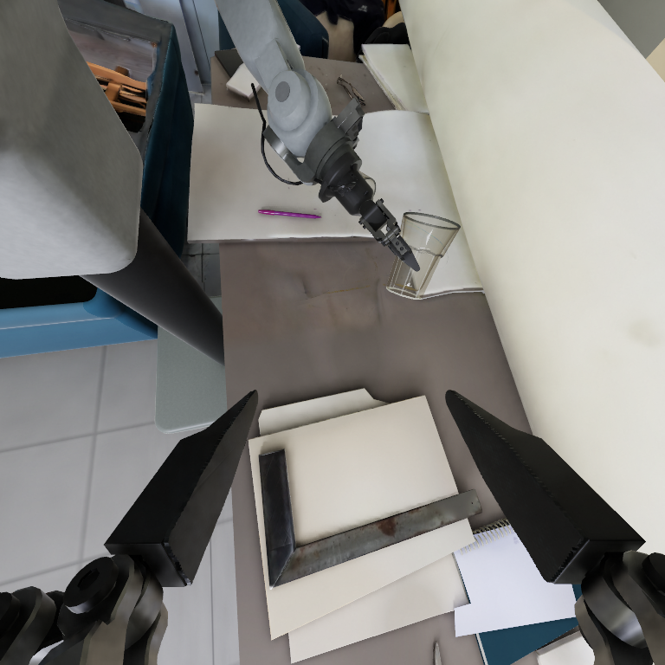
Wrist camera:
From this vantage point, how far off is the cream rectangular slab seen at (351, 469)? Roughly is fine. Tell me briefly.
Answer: Measured from the camera, the cream rectangular slab seen at (351, 469) is 15 in away.
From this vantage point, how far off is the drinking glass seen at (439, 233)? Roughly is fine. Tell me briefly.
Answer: Measured from the camera, the drinking glass seen at (439, 233) is 13 in away.
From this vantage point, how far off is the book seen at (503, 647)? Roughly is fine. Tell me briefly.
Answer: Measured from the camera, the book seen at (503, 647) is 13 in away.
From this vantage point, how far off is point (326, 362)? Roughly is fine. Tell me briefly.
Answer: Measured from the camera, point (326, 362) is 18 in away.
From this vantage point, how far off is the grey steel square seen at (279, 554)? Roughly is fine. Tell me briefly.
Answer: Measured from the camera, the grey steel square seen at (279, 554) is 13 in away.
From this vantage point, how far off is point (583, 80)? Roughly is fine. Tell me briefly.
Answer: Measured from the camera, point (583, 80) is 14 in away.
